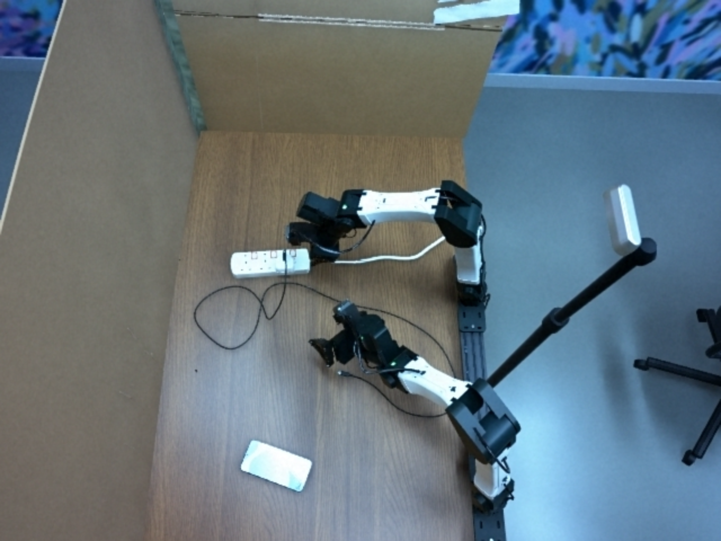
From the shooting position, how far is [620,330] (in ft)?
7.994

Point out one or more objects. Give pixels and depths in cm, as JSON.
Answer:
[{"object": "white socket strip", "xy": [255, 263], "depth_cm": 163.2}, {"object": "phone", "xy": [277, 460], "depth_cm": 144.0}]

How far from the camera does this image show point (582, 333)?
2.424 metres

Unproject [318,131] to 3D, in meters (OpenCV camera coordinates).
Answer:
(-0.129, -0.424, 1.844)

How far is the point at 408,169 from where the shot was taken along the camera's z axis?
1819mm

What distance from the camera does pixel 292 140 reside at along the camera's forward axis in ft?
6.042

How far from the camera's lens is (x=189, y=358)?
5.055 ft

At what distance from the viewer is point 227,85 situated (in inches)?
65.34

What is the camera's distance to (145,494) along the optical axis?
138.2 cm

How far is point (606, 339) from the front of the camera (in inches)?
95.16

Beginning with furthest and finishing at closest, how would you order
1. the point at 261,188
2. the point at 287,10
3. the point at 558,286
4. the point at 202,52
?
the point at 558,286 > the point at 261,188 > the point at 202,52 > the point at 287,10

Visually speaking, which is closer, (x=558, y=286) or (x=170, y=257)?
(x=170, y=257)

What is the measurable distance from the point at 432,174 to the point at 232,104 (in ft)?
2.017

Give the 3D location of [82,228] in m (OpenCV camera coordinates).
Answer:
(-0.475, -0.072, 1.036)

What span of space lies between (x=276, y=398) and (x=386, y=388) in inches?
10.96

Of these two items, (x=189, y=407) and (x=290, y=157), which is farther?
(x=290, y=157)

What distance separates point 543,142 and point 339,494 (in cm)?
199.7

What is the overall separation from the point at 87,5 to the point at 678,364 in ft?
7.680
